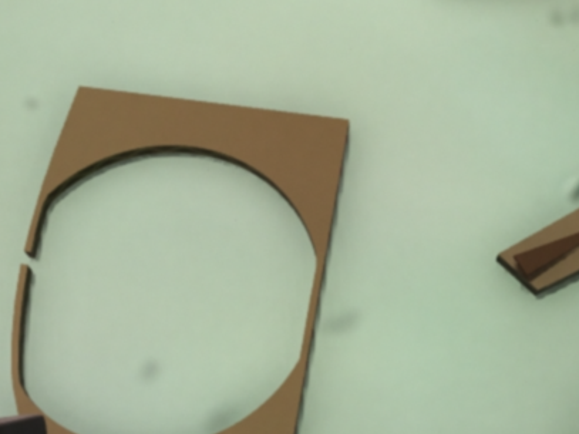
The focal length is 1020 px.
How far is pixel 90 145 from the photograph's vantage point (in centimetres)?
17.9

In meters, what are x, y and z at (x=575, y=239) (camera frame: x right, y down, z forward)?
(0.047, 0.004, 0.165)

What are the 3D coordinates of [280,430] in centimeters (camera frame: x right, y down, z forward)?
(-0.1, 3.3, 15.6)

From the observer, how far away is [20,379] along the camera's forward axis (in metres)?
0.163

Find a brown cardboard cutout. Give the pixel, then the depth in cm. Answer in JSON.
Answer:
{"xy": [110, 134], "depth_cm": 18.0}

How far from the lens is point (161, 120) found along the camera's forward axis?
18.1 centimetres

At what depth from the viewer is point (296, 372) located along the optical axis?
160 mm

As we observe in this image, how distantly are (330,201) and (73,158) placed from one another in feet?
0.150

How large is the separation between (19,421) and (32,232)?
65 millimetres

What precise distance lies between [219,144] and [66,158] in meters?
0.027

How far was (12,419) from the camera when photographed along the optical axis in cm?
11.3

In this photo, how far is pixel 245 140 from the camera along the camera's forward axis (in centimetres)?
17.8

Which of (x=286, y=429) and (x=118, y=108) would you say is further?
(x=118, y=108)

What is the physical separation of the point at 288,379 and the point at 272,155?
40mm

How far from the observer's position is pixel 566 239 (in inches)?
6.49

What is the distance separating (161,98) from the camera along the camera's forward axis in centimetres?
18.3

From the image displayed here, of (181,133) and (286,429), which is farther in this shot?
(181,133)
